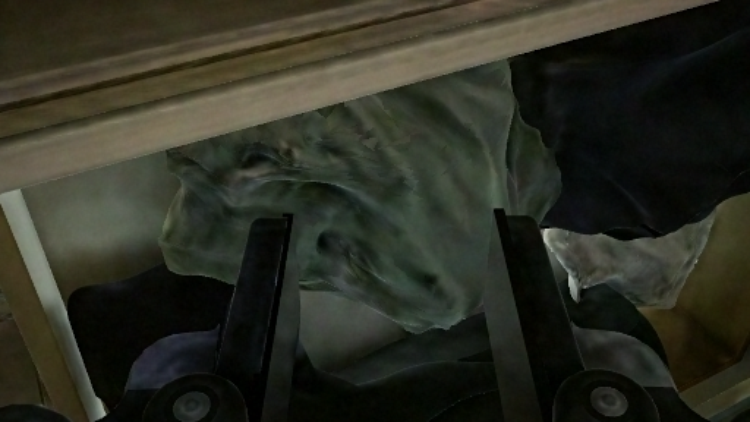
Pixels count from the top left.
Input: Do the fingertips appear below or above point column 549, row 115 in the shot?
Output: The fingertips appear below point column 549, row 115 in the shot.
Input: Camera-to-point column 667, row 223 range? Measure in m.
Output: 0.451 meters.
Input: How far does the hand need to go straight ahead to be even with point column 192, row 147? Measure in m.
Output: That'd be 0.226 meters.
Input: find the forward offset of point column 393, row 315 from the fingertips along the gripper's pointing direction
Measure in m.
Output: About 0.192 meters.
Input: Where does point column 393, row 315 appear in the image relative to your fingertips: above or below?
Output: Point column 393, row 315 appears below the fingertips in the image.
